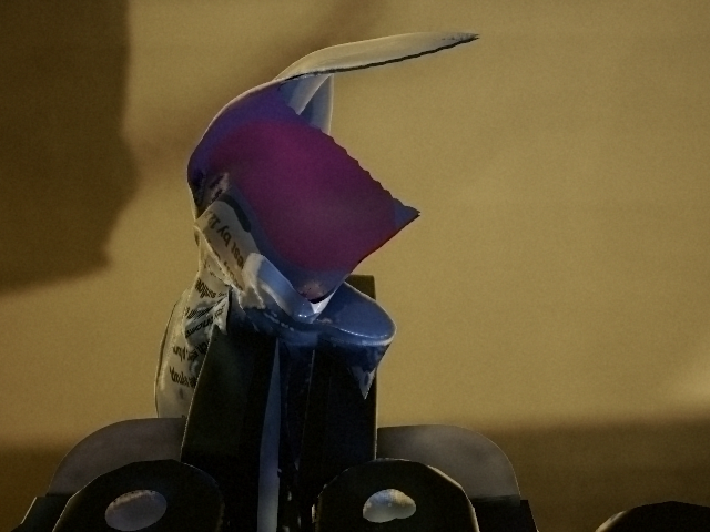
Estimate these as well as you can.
Q: Find how much deeper the spot at (550, 525) is than the spot at (331, 263) in this image.
A: About 0.14 meters.
Q: Any idea how far the snack pack at (274, 245) is from the spot at (550, 525)?
A: About 0.16 meters.
Q: Tell me how far it is between the spot at (64, 302) and the spot at (334, 470).
A: About 0.12 meters.
